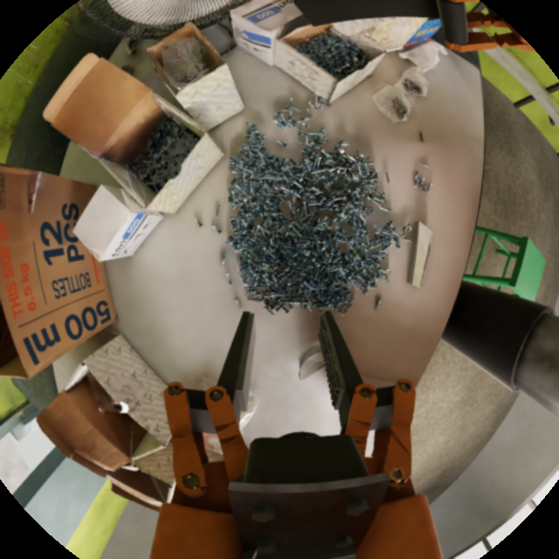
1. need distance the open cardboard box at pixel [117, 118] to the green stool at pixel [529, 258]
Measured point to point, the open cardboard box at pixel [117, 118] and the green stool at pixel [529, 258] are 154.8 cm apart.
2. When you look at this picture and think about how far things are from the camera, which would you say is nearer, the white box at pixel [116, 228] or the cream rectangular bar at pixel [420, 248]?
Depth-wise, of the white box at pixel [116, 228] and the cream rectangular bar at pixel [420, 248], the nearer is the white box.
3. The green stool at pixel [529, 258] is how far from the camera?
The green stool at pixel [529, 258] appears at a camera distance of 69.6 cm.
